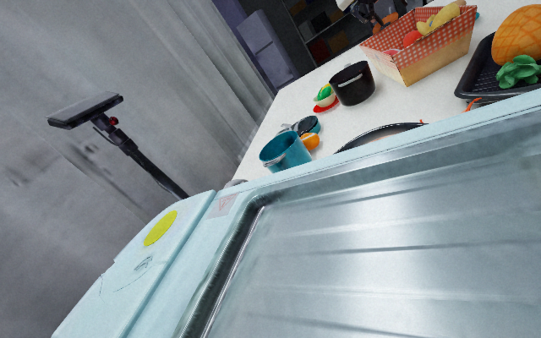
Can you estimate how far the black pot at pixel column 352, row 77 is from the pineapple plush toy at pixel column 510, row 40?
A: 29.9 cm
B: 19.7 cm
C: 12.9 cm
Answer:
A
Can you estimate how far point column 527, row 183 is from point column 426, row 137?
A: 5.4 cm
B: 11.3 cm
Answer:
A
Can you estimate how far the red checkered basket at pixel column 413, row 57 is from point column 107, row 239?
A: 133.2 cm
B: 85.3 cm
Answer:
B
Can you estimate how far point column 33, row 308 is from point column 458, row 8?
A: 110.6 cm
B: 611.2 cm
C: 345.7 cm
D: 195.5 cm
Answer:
A
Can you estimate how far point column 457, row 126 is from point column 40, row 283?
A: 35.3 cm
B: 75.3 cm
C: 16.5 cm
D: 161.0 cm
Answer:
B
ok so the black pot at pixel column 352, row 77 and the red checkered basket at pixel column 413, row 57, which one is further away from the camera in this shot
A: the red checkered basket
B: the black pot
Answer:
B
